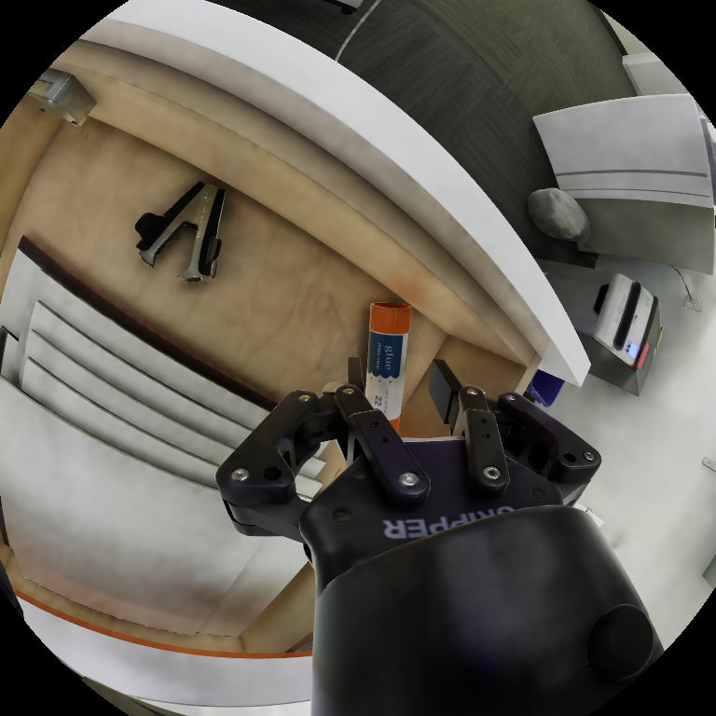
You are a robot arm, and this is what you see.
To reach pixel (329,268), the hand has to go left.
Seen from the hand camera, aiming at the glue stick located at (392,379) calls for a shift down.
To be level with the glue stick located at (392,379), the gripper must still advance 1.4 cm.
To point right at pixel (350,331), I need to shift 2.6 cm left and 1.3 cm up.
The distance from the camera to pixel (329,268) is 18.0 cm.
